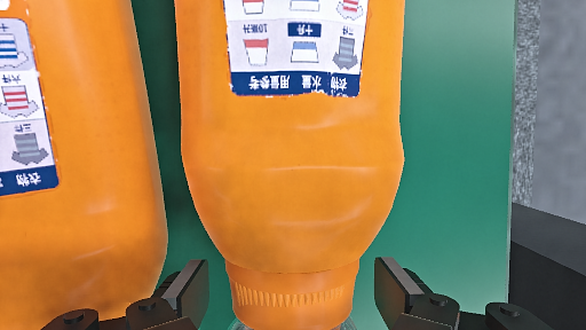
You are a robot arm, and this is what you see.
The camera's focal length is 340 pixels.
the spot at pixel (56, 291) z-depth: 10.7 cm
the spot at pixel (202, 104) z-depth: 11.2 cm
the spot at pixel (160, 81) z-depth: 16.9 cm
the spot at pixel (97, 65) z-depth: 11.6 cm
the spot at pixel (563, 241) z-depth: 47.6 cm
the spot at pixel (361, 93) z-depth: 11.5 cm
